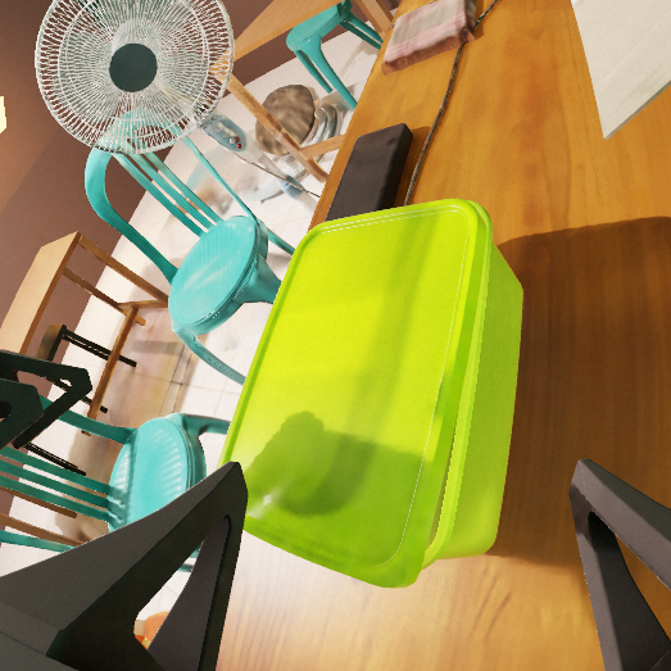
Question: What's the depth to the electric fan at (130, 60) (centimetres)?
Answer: 74.5 centimetres from the camera.

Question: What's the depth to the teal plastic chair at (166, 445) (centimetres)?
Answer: 114.4 centimetres from the camera.

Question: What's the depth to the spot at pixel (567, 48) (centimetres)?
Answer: 41.9 centimetres from the camera.

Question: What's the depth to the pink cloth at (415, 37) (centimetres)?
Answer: 59.9 centimetres from the camera.

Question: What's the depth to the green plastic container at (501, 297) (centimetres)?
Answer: 30.3 centimetres from the camera.

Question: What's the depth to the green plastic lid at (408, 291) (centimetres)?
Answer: 28.4 centimetres from the camera.

